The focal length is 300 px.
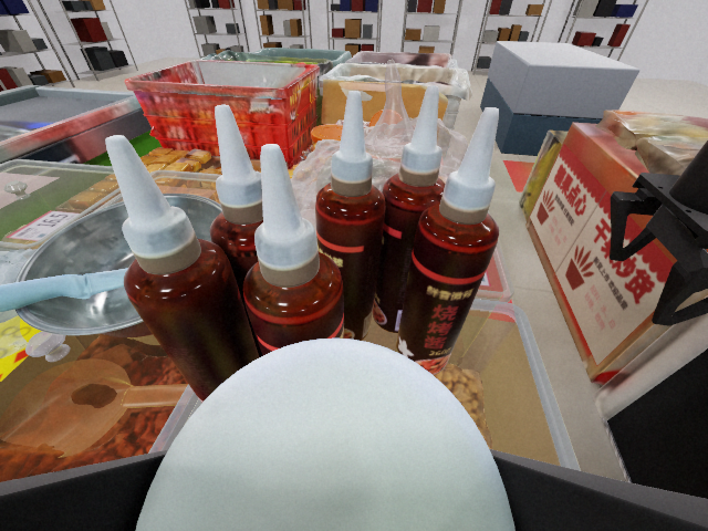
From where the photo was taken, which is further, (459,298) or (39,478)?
(459,298)

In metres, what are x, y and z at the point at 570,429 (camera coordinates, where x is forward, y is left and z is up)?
(1.157, -0.821, -0.623)

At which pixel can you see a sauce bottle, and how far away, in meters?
[437, 247], 0.181 meters

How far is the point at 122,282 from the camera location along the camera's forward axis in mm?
295

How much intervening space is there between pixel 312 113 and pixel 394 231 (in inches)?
36.11

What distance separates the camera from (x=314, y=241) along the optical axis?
0.13 m

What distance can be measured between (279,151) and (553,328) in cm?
176.5

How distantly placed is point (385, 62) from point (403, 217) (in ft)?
5.32

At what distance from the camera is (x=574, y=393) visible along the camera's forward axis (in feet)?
4.14

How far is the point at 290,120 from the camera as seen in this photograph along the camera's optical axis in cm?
81.3

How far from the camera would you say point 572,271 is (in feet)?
5.02

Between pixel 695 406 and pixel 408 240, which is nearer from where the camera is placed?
pixel 408 240

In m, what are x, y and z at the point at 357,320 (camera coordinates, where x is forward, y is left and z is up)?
(0.271, -0.003, -0.049)

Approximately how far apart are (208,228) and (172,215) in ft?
0.82

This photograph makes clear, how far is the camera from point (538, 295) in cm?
166.9

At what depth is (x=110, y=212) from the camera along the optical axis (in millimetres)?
349

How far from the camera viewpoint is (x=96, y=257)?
342 millimetres

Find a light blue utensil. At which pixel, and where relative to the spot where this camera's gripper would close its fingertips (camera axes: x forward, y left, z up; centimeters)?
(75, 282), offset (21.3, 24.6, 2.8)
